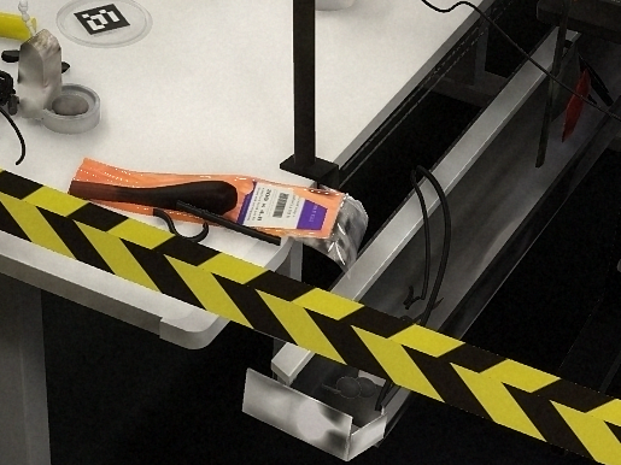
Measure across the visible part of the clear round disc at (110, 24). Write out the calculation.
Physical span ≈ 12.2 cm
Opposite edges: (56, 24), (152, 24)
Span in pixels = 152 - 56 = 96 px
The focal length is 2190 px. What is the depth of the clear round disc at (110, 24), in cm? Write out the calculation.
Distance from the camera = focal length · physical span / span in pixels = 2190 · 12.2 / 96 = 278.3 cm
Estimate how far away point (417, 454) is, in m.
3.335
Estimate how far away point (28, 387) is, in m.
2.851
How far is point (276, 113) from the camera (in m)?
2.654
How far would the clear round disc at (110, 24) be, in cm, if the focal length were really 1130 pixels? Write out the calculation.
Distance from the camera = focal length · physical span / span in pixels = 1130 · 12.2 / 96 = 143.6 cm
